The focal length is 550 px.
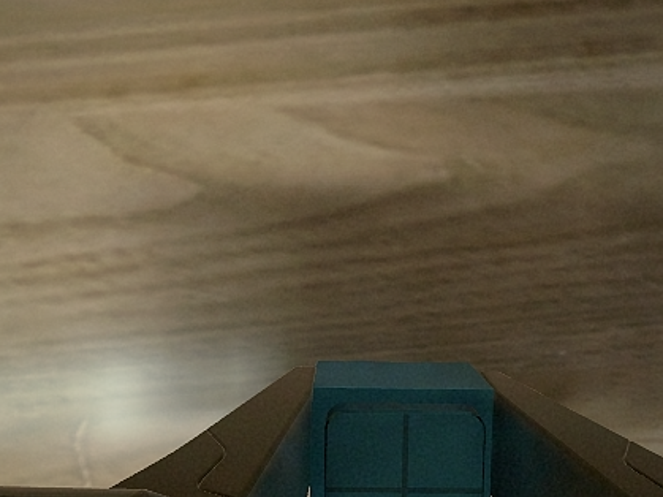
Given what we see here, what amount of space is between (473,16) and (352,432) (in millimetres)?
125

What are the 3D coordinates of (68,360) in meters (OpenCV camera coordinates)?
(-0.074, 0.031, 0.157)

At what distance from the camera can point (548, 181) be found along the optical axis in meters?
0.16

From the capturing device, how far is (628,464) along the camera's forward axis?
6.5 cm

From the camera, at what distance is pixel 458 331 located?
0.16m

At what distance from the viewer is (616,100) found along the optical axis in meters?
0.16

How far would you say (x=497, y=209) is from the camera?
15.8 centimetres

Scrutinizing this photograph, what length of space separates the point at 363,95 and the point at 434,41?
0.03 metres

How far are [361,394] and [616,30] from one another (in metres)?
0.13

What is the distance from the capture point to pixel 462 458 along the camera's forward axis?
0.09 metres

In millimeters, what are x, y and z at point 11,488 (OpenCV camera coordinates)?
(-20, 15, 35)

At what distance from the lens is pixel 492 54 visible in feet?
0.52

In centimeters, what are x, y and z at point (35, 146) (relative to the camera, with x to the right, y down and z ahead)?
(-8.2, -2.8, 15.7)

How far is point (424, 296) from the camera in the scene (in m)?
0.16

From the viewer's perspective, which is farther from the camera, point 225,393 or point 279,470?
point 225,393

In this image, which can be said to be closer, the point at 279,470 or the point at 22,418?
the point at 279,470

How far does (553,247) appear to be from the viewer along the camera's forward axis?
15.8 centimetres

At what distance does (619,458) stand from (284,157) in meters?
0.12

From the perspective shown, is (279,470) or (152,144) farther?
(152,144)

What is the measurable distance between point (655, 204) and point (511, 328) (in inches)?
2.20

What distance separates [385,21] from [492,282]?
81 mm
